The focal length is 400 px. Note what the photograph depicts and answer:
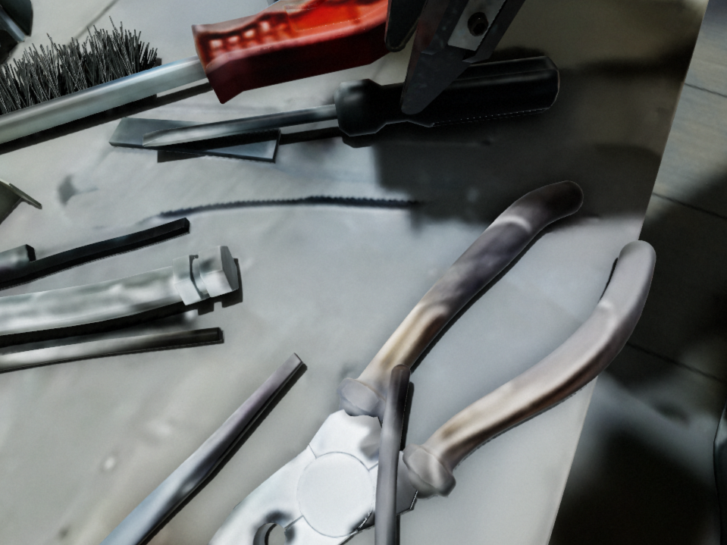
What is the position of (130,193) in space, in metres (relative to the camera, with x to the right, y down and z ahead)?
(-0.094, -0.032, 0.173)

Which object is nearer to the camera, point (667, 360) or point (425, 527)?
point (425, 527)

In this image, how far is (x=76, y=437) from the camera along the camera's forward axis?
0.14 meters

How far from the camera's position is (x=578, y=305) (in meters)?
0.14

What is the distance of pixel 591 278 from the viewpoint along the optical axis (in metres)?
0.14

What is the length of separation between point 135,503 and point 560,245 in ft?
0.56

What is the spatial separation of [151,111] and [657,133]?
224 mm

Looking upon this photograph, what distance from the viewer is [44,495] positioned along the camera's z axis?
13.0 centimetres

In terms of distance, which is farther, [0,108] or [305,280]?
[0,108]

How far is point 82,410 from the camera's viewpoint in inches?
5.49

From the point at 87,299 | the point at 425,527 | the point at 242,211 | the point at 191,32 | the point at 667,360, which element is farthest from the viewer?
the point at 667,360

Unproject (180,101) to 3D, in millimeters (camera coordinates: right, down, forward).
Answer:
(-82, -77, 191)

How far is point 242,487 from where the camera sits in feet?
0.41

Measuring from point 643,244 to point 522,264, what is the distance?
0.04 metres

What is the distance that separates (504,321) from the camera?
0.14 metres

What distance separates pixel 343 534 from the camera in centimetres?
10.9

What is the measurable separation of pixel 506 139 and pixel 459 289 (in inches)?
3.16
